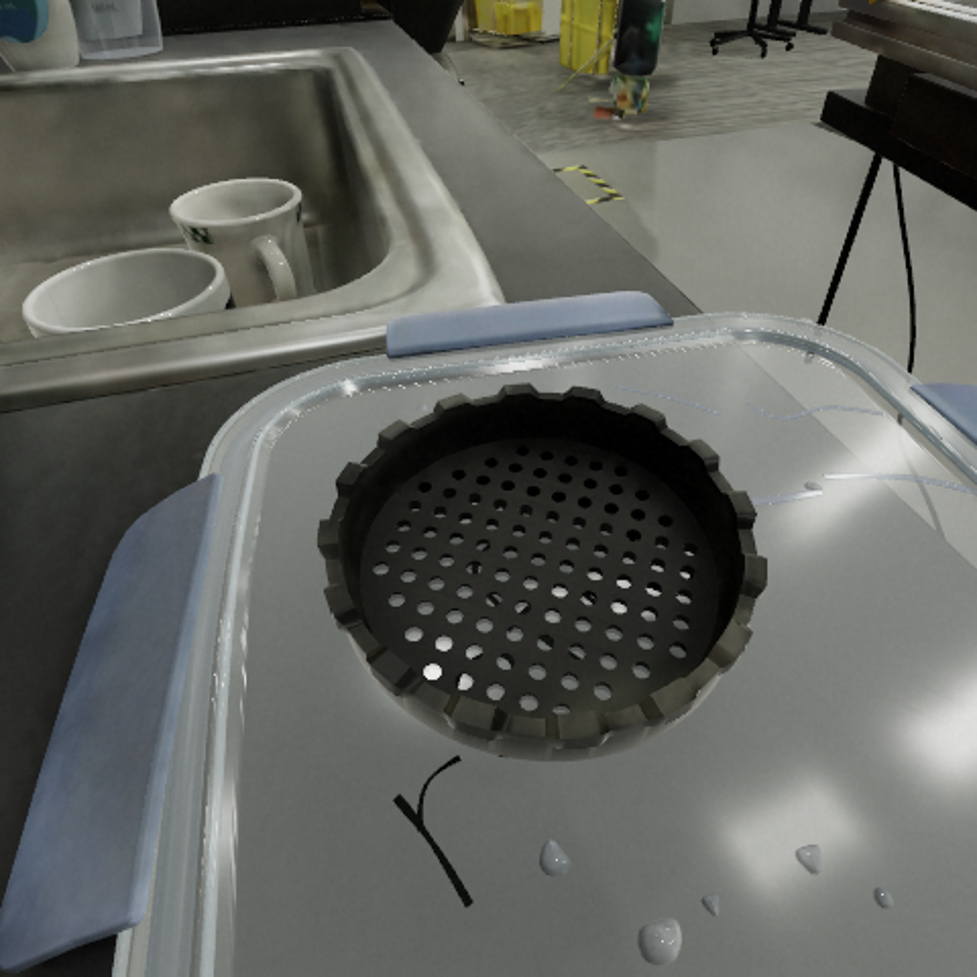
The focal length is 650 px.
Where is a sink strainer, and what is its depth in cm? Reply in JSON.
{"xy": [493, 465], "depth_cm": 13.6}
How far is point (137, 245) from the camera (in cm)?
60.5
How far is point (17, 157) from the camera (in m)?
0.56
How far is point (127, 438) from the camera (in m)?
0.18
